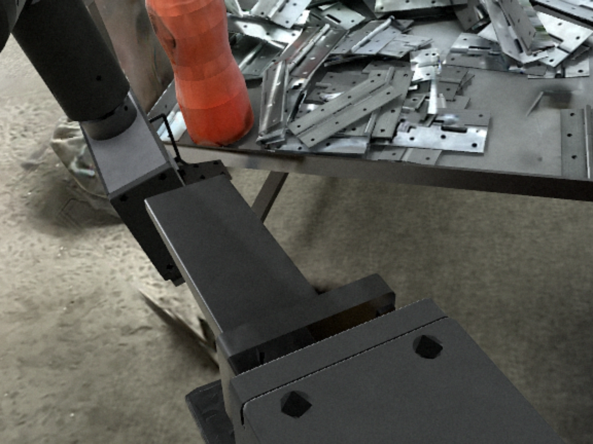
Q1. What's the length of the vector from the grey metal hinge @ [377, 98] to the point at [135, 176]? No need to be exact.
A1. The estimated distance from the point at [135, 176] to the grey metal hinge @ [377, 98] is 0.47 metres.

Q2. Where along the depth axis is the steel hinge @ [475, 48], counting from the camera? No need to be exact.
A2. Looking through the camera, the steel hinge @ [475, 48] is about 0.93 metres away.

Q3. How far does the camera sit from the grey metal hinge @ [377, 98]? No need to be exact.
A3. The grey metal hinge @ [377, 98] is at a depth of 0.86 metres.

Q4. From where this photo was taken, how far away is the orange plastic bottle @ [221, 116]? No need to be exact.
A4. From the lens, the orange plastic bottle @ [221, 116] is about 0.86 metres away.

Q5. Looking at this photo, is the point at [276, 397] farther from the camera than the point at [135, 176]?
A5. Nope.

